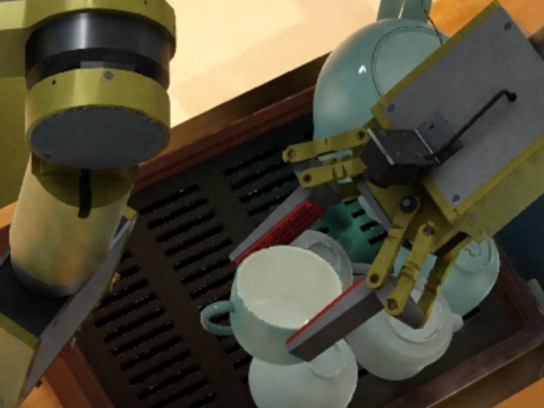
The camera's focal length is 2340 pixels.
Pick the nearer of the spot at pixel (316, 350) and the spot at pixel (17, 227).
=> spot at pixel (17, 227)
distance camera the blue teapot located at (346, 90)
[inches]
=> 57.1
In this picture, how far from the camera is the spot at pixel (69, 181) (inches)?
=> 40.9
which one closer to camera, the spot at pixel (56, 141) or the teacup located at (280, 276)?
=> spot at pixel (56, 141)
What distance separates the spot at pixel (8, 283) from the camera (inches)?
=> 44.4
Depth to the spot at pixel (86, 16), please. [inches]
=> 39.2
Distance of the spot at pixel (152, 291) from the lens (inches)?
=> 56.9
